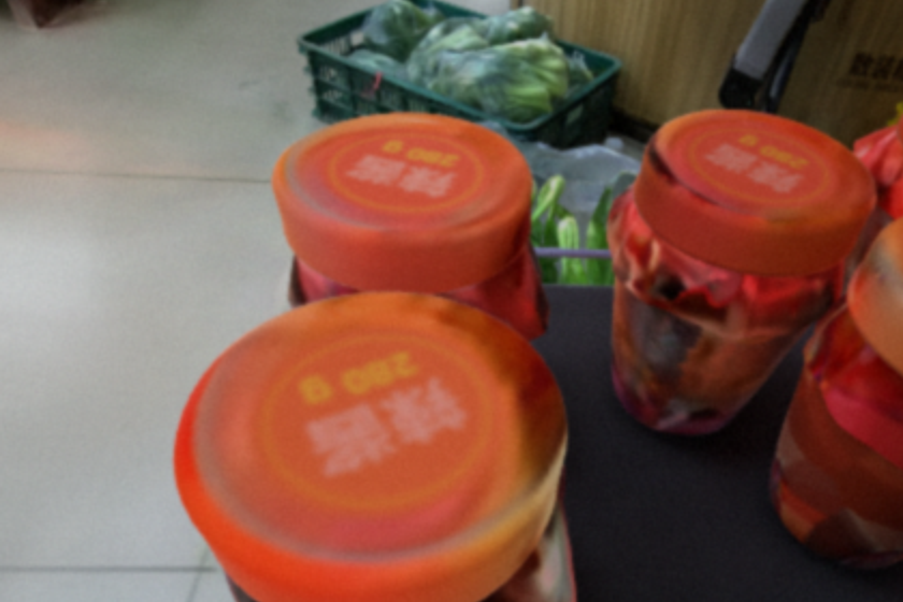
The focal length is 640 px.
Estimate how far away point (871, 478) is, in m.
0.22
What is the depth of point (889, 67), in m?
1.18
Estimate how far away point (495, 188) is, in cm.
21.3
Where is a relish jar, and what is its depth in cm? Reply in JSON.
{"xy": [693, 259], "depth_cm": 23.2}
